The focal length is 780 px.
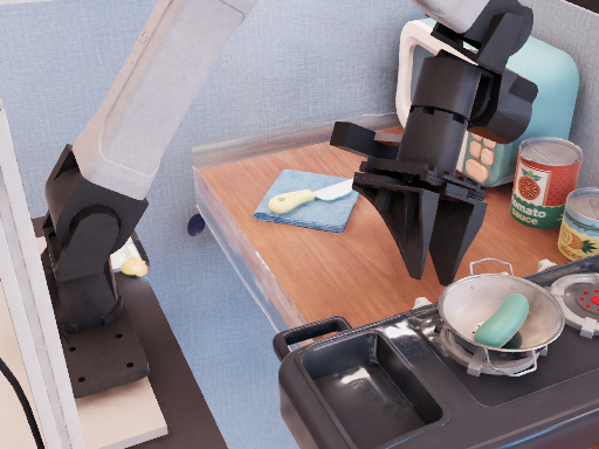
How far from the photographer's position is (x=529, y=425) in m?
0.557

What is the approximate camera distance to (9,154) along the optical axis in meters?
0.339

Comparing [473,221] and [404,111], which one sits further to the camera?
[404,111]

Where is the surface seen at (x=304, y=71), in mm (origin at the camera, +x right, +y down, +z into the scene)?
(7, -205, 1043)

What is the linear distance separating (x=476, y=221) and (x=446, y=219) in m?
0.030

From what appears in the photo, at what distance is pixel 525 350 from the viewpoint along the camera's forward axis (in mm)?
575

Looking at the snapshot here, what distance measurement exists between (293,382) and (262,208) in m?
0.316

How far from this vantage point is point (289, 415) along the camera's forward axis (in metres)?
0.602

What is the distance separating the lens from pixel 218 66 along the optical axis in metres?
1.014

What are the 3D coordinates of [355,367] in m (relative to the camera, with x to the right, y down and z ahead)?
(0.047, 0.120, 0.652)

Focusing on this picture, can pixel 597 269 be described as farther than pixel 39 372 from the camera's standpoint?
Yes

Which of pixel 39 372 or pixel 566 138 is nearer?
pixel 39 372

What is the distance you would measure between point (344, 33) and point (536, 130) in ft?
0.965

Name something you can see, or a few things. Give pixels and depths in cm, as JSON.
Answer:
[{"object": "cucumber", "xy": [495, 324], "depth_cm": 60.3}, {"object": "silver metal pan", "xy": [475, 303], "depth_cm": 65.6}, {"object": "toy knife", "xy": [290, 201], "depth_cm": 86.7}, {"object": "tomato sauce can", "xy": [527, 206], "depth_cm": 84.3}, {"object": "blue rag", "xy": [317, 216], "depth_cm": 86.2}]

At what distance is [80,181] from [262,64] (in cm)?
47.1

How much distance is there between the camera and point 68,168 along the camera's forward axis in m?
0.652

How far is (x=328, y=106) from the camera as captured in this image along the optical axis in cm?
107.8

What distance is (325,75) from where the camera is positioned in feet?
3.450
